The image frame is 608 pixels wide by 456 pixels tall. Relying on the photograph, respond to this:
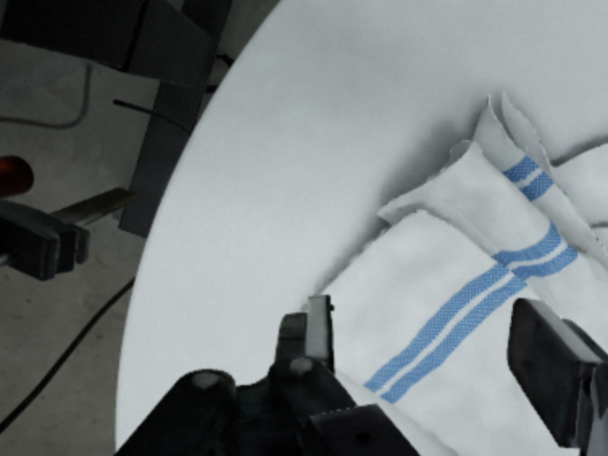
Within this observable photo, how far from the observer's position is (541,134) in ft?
1.158

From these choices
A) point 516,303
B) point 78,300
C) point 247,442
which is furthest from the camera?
point 78,300

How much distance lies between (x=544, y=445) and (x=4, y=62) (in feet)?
3.338

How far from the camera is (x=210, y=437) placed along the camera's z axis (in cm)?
10.1

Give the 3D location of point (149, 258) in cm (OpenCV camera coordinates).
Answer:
(-9.6, 1.9, 36.3)

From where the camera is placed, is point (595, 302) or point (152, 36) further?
point (152, 36)

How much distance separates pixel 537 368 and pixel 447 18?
251 mm

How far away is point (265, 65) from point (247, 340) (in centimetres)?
17.1

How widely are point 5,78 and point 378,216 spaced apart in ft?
2.943

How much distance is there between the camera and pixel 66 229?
270 millimetres

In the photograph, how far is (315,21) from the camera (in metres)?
0.338

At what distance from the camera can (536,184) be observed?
33.0cm

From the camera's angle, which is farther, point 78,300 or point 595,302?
point 78,300

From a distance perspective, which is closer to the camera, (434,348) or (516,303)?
(516,303)

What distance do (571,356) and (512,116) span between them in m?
0.244

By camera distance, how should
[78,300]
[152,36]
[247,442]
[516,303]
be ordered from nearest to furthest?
[247,442]
[516,303]
[152,36]
[78,300]

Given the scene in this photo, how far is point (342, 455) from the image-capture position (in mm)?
86

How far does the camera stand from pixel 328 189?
0.357 metres

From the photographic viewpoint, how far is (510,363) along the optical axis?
0.162 m

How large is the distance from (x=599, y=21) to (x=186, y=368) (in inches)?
12.87

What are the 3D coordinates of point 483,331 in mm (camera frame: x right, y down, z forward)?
(107, 62, 350)

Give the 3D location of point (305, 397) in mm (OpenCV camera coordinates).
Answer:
(0, 31, 108)

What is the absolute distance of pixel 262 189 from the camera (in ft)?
1.168
